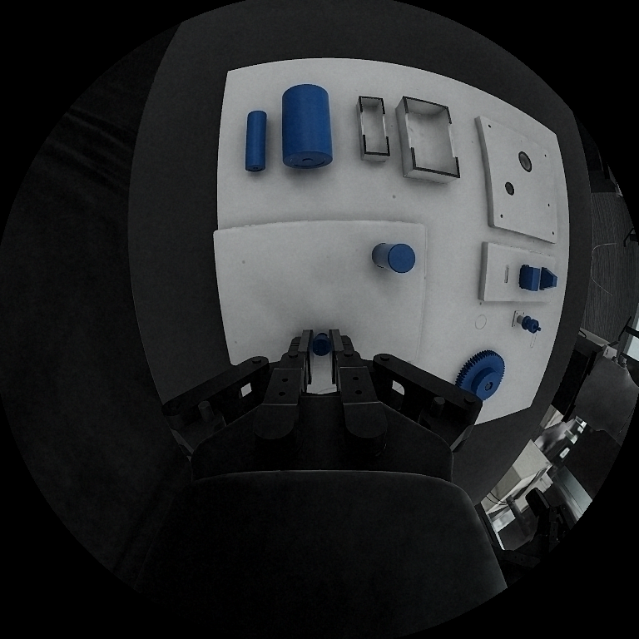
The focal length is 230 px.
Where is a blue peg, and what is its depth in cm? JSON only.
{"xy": [399, 260], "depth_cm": 11.1}
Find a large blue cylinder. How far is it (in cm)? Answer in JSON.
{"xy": [298, 112], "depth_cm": 9.8}
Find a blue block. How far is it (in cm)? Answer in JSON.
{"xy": [533, 273], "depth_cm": 13.2}
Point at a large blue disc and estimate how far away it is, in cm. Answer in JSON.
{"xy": [484, 373], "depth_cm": 17.2}
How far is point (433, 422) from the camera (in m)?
0.07
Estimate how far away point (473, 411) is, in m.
0.07
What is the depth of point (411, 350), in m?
0.17
